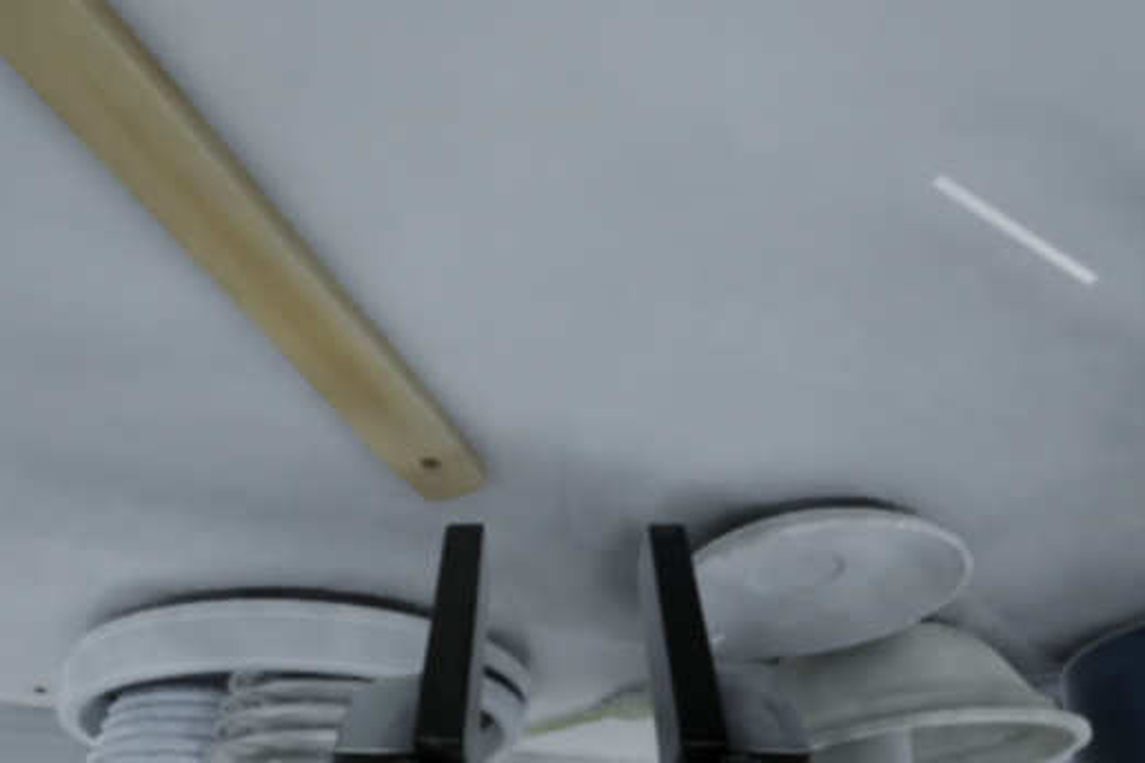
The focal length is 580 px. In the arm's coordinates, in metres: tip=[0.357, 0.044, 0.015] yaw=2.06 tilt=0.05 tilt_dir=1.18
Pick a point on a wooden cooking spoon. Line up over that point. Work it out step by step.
Wooden cooking spoon: pixel (380, 398)
Going straight down, the gripper lands at: (553, 348)
Offset right in the image ≈ -0.047 m
Offset up in the image ≈ -0.010 m
Image right, in the arm's axes = (cos(yaw), sin(yaw)) = (cos(2.06), sin(2.06)) = (-0.470, 0.883)
Image up, in the arm's axes = (-sin(yaw), cos(yaw)) = (-0.883, -0.470)
Move = offset right × image right + offset up × image up = -0.047 × (-0.470, 0.883) + (-0.010) × (-0.883, -0.470) = (0.031, -0.037) m
New position = tip + move = (0.357, 0.044) + (0.031, -0.037) = (0.388, 0.007) m
Length of the move = √(0.031² + (-0.037)²) = 0.048 m
Lined up before the move (within 0.02 m)? 0.048 ≥ 0.02, so no
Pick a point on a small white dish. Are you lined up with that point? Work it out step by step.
Small white dish: pixel (848, 568)
Going straight down, the gripper lands at: (553, 348)
Offset right in the image ≈ 0.123 m
Offset up in the image ≈ -0.122 m
Image right, in the arm's axes = (cos(yaw), sin(yaw)) = (cos(2.06), sin(2.06)) = (-0.470, 0.883)
Image up, in the arm's axes = (-sin(yaw), cos(yaw)) = (-0.883, -0.470)
Move = offset right × image right + offset up × image up = 0.123 × (-0.470, 0.883) + (-0.122) × (-0.883, -0.470) = (0.050, 0.166) m
New position = tip + move = (0.357, 0.044) + (0.050, 0.166) = (0.407, 0.210) m
Length of the move = √(0.050² + 0.166²) = 0.173 m
Lined up (within 0.02 m)? 0.173 ≥ 0.02, so no
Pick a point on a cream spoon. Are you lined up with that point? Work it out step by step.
Cream spoon: pixel (629, 702)
Going straight down, the gripper lands at: (553, 348)
Offset right in the image ≈ 0.049 m
Offset up in the image ≈ -0.296 m
Image right, in the arm's axes = (cos(yaw), sin(yaw)) = (cos(2.06), sin(2.06)) = (-0.470, 0.883)
Image up, in the arm's axes = (-sin(yaw), cos(yaw)) = (-0.883, -0.470)
Move = offset right × image right + offset up × image up = 0.049 × (-0.470, 0.883) + (-0.296) × (-0.883, -0.470) = (0.238, 0.182) m
New position = tip + move = (0.357, 0.044) + (0.238, 0.182) = (0.595, 0.226) m
Length of the move = √(0.238² + 0.182²) = 0.300 m
Lined up (within 0.02 m)? 0.300 ≥ 0.02, so no
